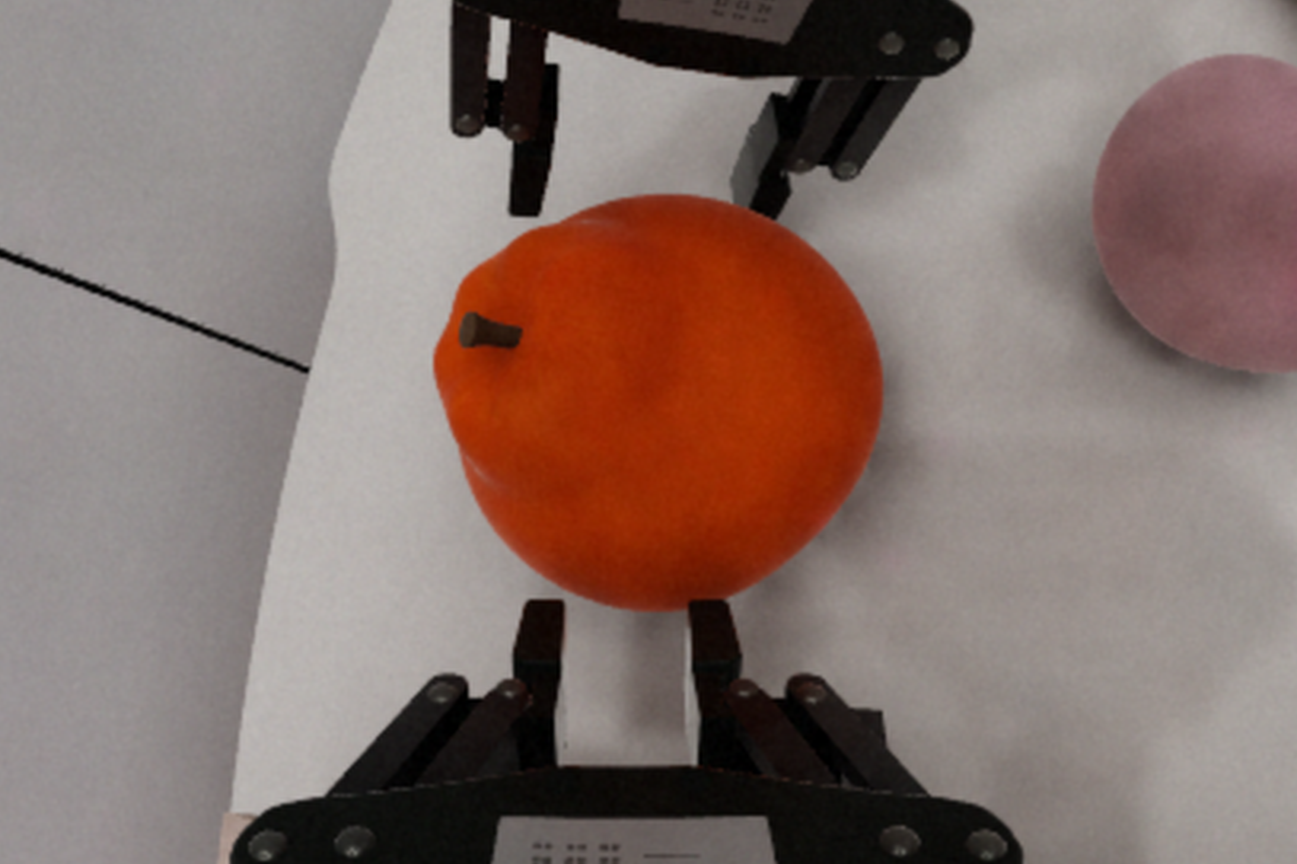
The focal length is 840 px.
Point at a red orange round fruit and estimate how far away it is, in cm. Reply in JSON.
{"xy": [610, 333], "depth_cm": 12.5}
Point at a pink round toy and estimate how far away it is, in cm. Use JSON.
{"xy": [1231, 215], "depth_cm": 10.5}
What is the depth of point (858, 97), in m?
0.144
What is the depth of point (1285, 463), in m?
0.141
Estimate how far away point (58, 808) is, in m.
0.222
